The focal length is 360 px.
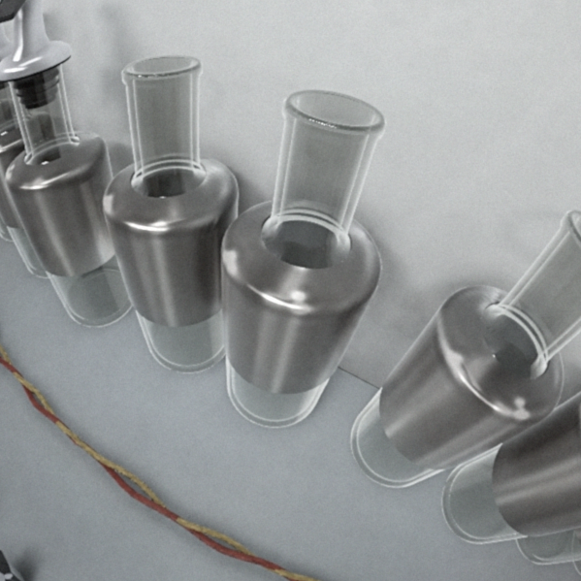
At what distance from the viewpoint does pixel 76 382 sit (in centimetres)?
18.1

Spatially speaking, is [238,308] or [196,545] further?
[196,545]

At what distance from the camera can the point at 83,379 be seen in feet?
0.599

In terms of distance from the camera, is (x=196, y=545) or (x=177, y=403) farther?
(x=177, y=403)

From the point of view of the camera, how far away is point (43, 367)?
0.182 m

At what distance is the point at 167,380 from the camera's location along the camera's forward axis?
0.628ft

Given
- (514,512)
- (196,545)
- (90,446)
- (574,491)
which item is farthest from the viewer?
(90,446)

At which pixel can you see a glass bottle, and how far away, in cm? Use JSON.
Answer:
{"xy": [289, 312], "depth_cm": 10.1}

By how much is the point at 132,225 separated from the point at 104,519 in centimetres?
14.1

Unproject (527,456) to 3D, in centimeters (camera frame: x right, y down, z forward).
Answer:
(9.2, 6.3, 10.9)

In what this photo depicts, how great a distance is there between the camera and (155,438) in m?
0.169

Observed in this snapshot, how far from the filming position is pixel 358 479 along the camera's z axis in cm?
16.9

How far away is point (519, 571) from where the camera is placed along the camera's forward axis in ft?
0.441

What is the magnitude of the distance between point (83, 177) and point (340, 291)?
12.0 centimetres

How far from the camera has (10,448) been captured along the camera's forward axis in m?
0.147

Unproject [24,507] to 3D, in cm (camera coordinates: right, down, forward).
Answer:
(-14.1, 11.0, 12.9)

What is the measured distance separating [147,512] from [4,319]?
16.6 cm

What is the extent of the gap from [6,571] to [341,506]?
6.67 inches
